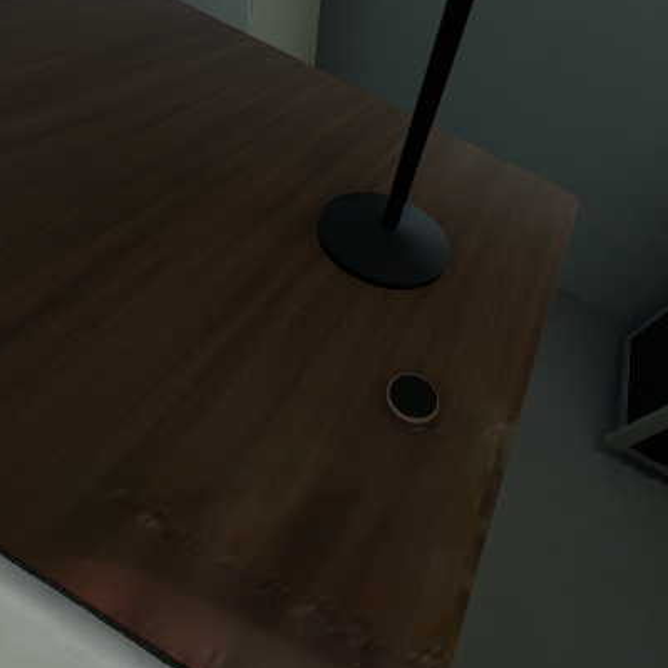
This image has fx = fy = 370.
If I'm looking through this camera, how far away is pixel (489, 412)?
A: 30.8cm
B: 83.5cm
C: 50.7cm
A: 30.8cm

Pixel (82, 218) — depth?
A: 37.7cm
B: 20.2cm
A: 37.7cm

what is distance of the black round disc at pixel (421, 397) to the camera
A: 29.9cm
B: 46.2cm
A: 29.9cm

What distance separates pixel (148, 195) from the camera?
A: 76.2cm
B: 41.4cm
B: 41.4cm

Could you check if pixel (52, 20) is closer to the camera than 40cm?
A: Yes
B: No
B: No

